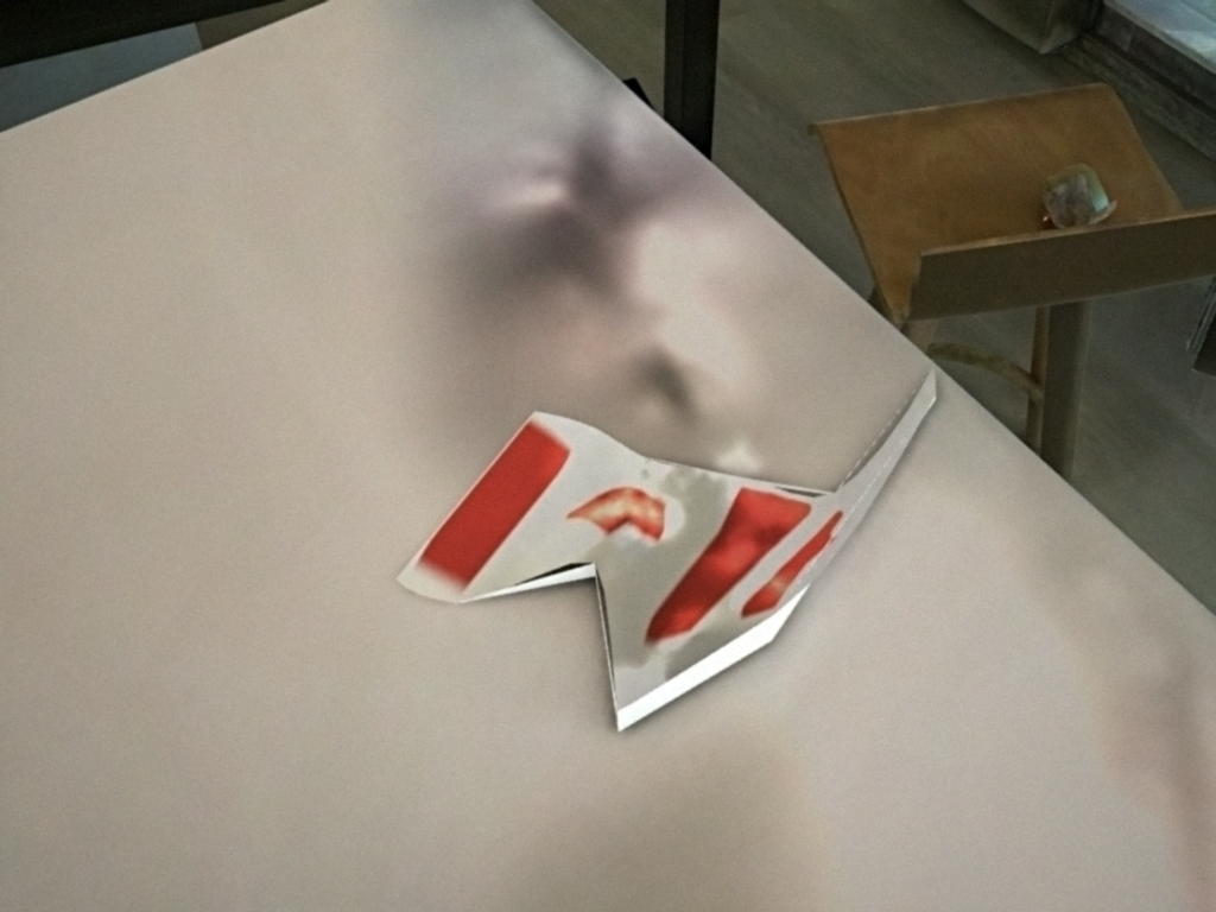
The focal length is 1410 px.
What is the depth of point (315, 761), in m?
0.78
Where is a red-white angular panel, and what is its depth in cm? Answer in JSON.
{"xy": [658, 524], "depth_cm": 86.2}
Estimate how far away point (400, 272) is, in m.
1.01
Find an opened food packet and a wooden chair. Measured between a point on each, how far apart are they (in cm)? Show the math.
Opened food packet: pixel (1071, 191), depth: about 142.9 cm
Wooden chair: pixel (964, 221), depth: about 149.5 cm
Gap across the image: about 9.4 cm
Depth gap = 149.5 - 142.9 = 6.6 cm
Distance = sqrt(gap across the image^2 + depth gap^2) = sqrt(9.4^2 + 6.6^2) = 11.5 cm
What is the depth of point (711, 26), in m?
2.00
